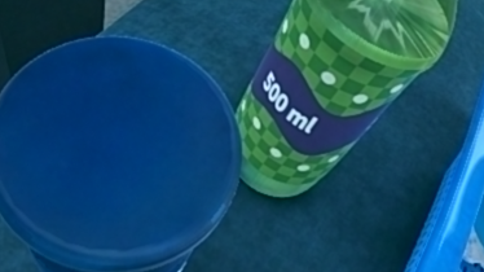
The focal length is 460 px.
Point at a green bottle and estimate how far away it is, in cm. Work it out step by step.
Position in the image: (309, 88)
Endpoints: (285, 16), (398, 94)
Span in the image = sqrt((398 - 285)**2 + (94 - 16)**2) = 137 px
Real span ~ 5.7 cm
Distance = focal length * real span / span in the image = 460 * 5.7 / 137 = 19.1 cm
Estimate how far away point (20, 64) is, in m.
0.417
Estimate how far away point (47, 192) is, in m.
0.074
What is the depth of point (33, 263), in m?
0.232
